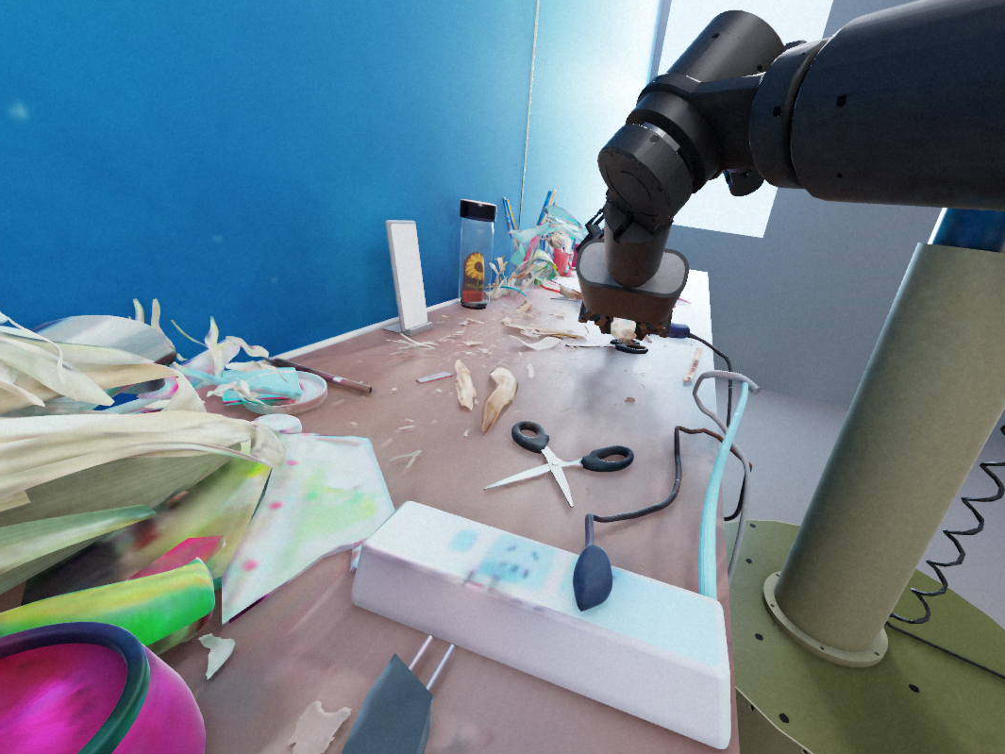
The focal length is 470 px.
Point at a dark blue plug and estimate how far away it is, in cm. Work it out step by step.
Pixel: (597, 573)
Endpoints: (587, 546), (596, 605)
Size in pixels = sqrt((596 - 587)**2 + (605 - 546)**2) = 60 px
Physical size ~ 2.9 cm
Distance from the camera = focal length * physical size / size in pixels = 470 * 2.9 / 60 = 22.7 cm
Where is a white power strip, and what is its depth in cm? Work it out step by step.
Pixel: (481, 606)
Endpoints: (370, 536), (730, 679)
Size in pixels = sqrt((730 - 370)**2 + (679 - 536)**2) = 387 px
Physical size ~ 18.4 cm
Distance from the camera = focal length * physical size / size in pixels = 470 * 18.4 / 387 = 22.3 cm
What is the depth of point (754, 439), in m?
2.350
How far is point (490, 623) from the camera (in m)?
0.226
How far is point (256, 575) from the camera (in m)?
0.252
